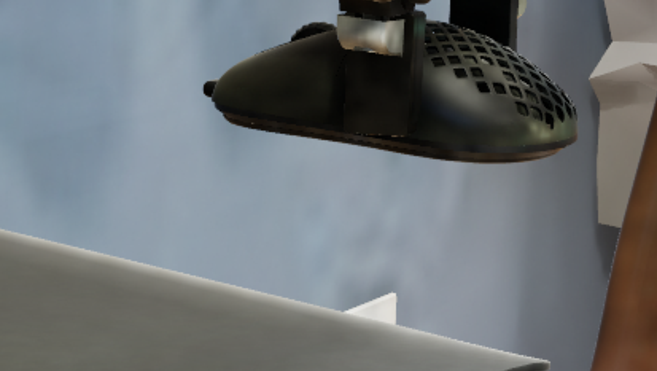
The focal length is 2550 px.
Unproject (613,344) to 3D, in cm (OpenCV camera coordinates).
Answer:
(14.2, 7.9, 127.5)

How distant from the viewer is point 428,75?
2.529ft

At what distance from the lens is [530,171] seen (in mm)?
2002

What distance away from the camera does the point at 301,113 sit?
78.7 centimetres

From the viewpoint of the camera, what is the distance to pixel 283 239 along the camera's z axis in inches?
67.17

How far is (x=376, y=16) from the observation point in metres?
0.75

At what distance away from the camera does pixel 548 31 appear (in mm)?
1993

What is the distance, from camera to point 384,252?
1.82m

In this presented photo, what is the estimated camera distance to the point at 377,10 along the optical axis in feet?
2.45

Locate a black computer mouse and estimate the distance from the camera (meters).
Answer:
(482, 113), 0.764 meters
